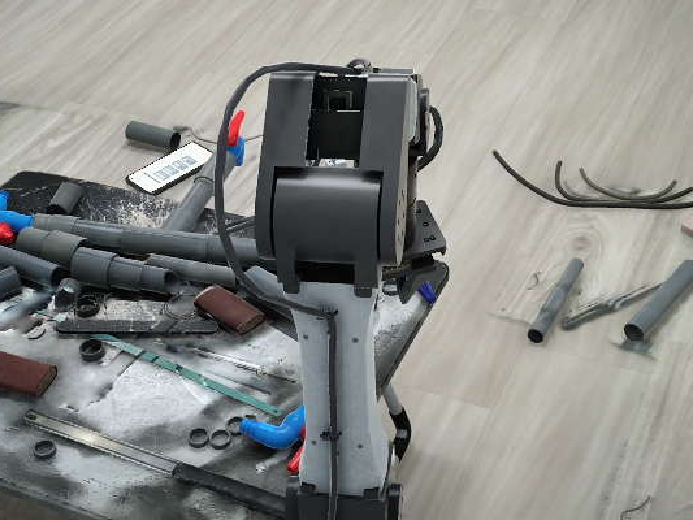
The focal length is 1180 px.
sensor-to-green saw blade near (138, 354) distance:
1.25 m
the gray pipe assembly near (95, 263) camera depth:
1.31 m
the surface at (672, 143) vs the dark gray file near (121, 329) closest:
The dark gray file near (121, 329)
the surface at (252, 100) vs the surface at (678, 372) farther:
The surface at (252, 100)
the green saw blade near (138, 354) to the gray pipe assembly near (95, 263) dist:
0.13 m
